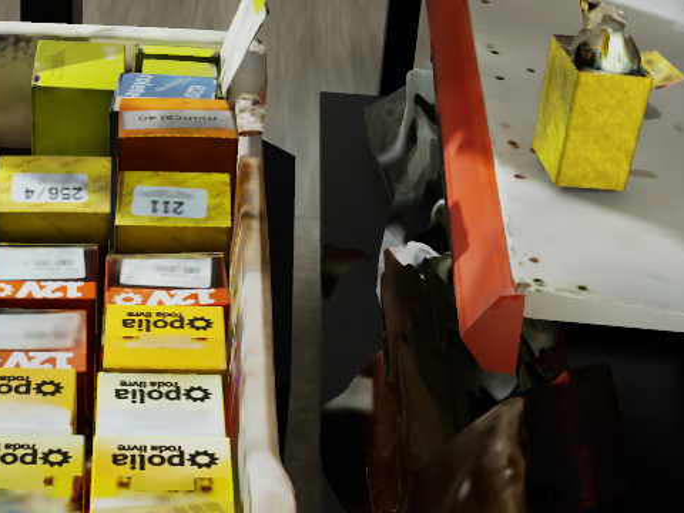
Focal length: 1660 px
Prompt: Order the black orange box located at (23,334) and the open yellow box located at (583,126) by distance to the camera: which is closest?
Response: The black orange box

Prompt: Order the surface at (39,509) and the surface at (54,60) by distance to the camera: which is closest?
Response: The surface at (39,509)

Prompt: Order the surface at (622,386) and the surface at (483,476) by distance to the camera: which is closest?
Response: The surface at (483,476)

